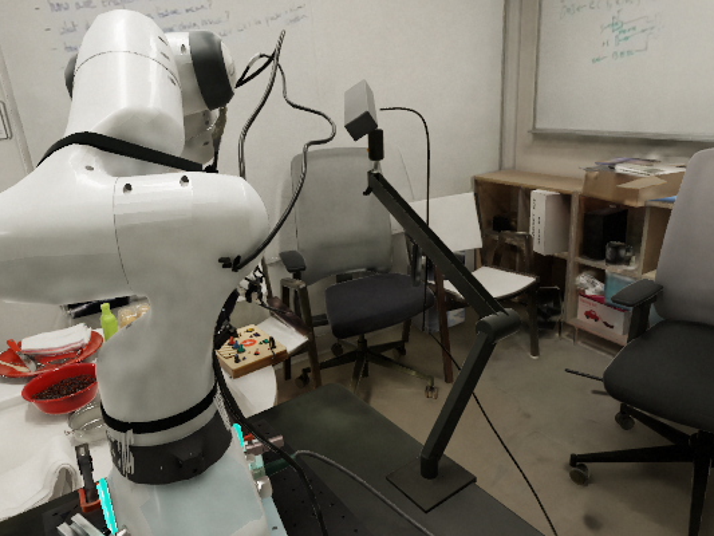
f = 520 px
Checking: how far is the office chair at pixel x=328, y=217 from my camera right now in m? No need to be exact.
2.4 m
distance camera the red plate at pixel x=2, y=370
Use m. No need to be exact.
1.3 m
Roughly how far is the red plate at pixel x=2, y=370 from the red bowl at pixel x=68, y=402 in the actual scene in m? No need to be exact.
0.3 m
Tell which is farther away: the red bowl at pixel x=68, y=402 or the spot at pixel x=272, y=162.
the spot at pixel x=272, y=162
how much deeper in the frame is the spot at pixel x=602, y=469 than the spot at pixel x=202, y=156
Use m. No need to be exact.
1.0 m
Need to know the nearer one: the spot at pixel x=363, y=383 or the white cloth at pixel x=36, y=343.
the white cloth at pixel x=36, y=343
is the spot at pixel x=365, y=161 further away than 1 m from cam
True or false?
true
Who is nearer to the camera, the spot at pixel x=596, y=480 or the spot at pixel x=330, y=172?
the spot at pixel x=596, y=480
